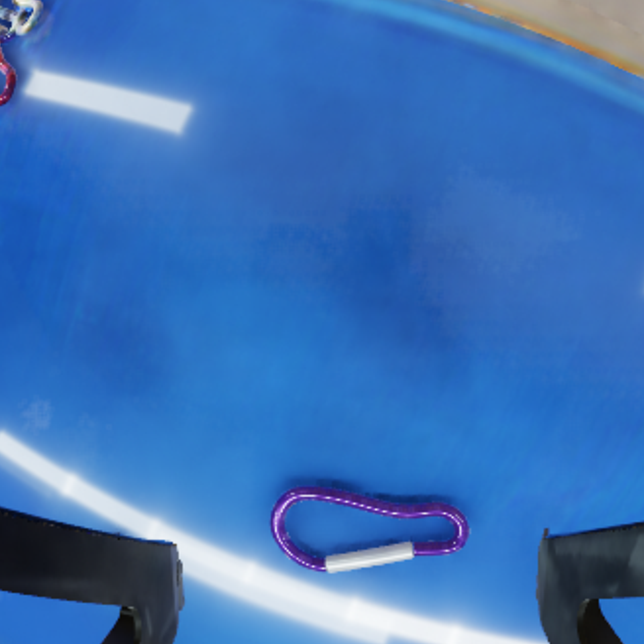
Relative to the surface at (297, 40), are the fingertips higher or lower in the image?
lower
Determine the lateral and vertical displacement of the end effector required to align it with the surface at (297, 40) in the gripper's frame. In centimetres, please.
left 1.9 cm, up 12.7 cm
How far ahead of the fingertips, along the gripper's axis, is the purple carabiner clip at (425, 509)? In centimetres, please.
3.3 cm
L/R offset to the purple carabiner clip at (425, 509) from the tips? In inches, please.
right 0.6 in
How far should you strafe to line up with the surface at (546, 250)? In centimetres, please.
right 4.6 cm
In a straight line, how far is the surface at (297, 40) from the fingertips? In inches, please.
5.3 in
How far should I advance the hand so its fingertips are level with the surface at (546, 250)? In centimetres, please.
3.6 cm
